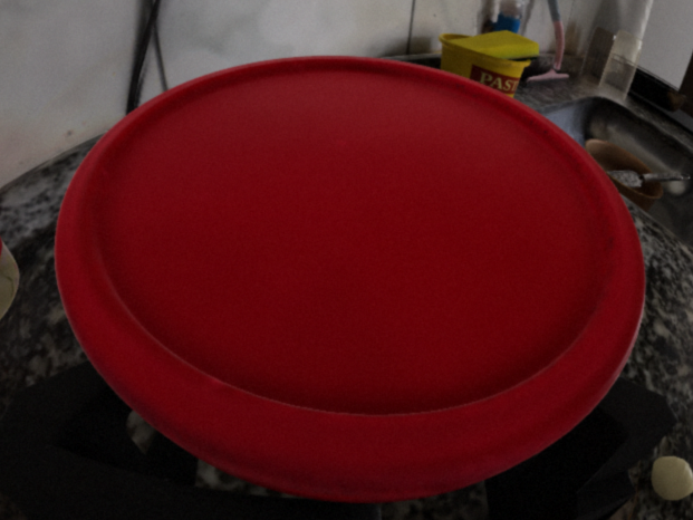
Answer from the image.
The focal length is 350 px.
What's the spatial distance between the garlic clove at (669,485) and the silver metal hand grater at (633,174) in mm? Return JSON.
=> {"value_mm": 624}
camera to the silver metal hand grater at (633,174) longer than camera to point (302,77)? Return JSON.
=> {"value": true}
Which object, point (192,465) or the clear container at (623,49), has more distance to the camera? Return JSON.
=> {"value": "clear container at (623,49)"}
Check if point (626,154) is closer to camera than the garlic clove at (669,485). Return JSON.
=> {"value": false}
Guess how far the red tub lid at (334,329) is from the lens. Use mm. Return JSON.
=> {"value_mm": 35}
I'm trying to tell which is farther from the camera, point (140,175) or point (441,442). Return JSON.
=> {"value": "point (140,175)"}
